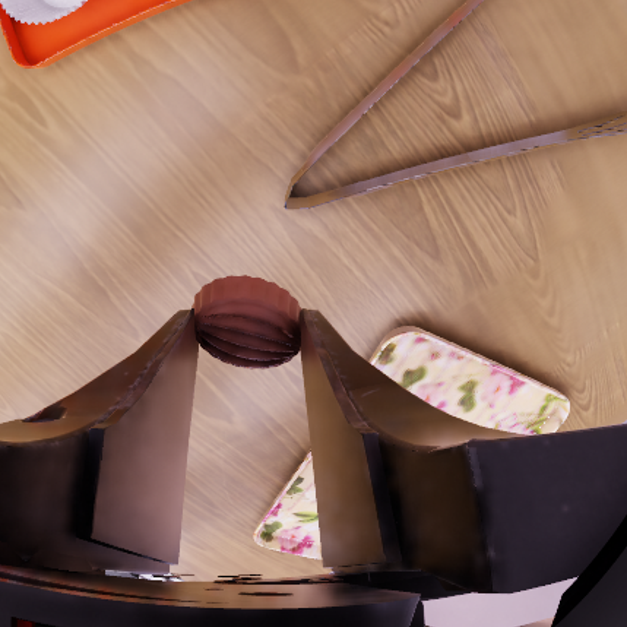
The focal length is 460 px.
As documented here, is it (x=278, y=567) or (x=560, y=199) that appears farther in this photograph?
(x=278, y=567)

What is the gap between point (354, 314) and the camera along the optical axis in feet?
1.118

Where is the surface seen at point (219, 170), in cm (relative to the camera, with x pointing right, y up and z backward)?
(-5.9, 9.2, -28.3)

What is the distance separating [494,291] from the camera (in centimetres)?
33.9

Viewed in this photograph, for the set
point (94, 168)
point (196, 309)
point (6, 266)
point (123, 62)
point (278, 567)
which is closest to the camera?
point (196, 309)

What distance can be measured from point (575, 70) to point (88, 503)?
1.168ft

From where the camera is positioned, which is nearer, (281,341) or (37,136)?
(281,341)

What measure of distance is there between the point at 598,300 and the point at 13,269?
18.82 inches

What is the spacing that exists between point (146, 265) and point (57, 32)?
0.175 metres

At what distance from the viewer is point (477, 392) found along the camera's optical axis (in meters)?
0.379

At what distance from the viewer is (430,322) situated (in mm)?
348

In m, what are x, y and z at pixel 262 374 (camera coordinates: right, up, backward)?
(-0.040, -0.049, -0.362)

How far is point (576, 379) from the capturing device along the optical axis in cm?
38.9

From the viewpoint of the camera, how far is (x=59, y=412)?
7.1 cm

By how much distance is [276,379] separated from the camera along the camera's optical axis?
0.365 meters

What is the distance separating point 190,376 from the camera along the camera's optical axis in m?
0.132

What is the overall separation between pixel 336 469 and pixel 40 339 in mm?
336
